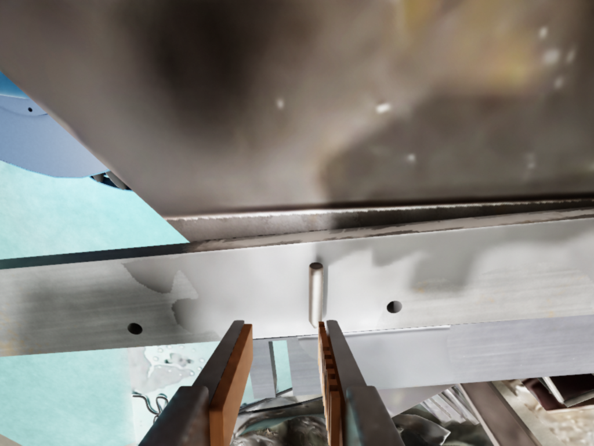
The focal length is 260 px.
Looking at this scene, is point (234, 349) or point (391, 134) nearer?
point (234, 349)

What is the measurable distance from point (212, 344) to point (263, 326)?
1.177 meters

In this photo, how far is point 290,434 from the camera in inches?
45.55

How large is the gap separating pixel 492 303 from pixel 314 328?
0.362 feet

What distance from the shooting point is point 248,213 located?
15.4 centimetres

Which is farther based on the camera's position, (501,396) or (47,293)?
(501,396)

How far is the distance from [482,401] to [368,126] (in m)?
1.117

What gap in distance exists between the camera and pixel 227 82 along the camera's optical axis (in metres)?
0.129

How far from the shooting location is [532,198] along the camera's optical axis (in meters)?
0.150

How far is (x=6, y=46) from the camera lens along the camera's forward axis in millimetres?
124

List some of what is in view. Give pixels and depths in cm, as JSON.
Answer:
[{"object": "pointed pin", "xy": [318, 275], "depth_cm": 14.2}]

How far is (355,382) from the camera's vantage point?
0.209ft

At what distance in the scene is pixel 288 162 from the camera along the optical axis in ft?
0.470

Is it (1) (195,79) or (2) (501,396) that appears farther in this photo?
(2) (501,396)

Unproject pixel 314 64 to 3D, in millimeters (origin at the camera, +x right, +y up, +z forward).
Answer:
(9, 78, 126)

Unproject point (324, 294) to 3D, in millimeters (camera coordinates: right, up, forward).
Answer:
(17, -43, 156)

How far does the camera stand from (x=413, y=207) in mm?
152

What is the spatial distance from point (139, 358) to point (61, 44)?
144.4 centimetres
